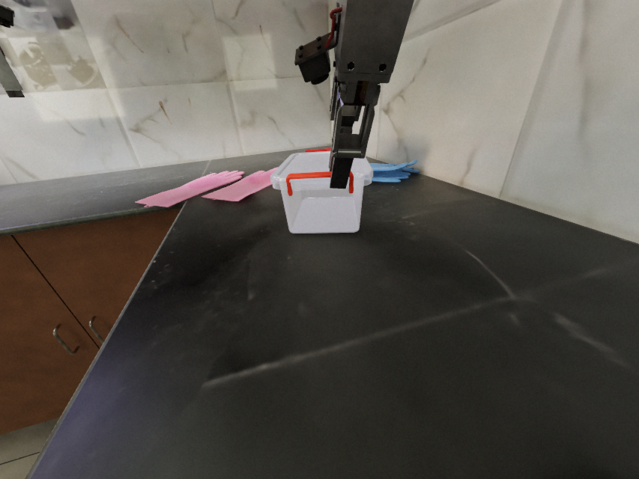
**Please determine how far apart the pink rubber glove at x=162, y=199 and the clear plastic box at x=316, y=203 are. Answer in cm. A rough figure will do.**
From the pink rubber glove at x=162, y=199 to the clear plastic box at x=316, y=203 it is 46 centimeters.

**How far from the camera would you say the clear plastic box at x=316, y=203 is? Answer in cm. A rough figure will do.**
Looking through the camera, the clear plastic box at x=316, y=203 is about 35 centimeters away.

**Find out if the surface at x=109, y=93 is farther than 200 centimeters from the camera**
No

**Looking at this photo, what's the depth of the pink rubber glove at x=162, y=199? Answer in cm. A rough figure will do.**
Relative to the camera, the pink rubber glove at x=162, y=199 sits at a depth of 58 centimeters.

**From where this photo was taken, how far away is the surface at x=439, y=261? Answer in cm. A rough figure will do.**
The surface at x=439, y=261 lies at roughly 30 centimeters from the camera.

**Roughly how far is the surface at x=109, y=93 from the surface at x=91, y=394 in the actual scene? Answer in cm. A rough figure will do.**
The distance separating the surface at x=109, y=93 and the surface at x=91, y=394 is roughly 117 centimeters.

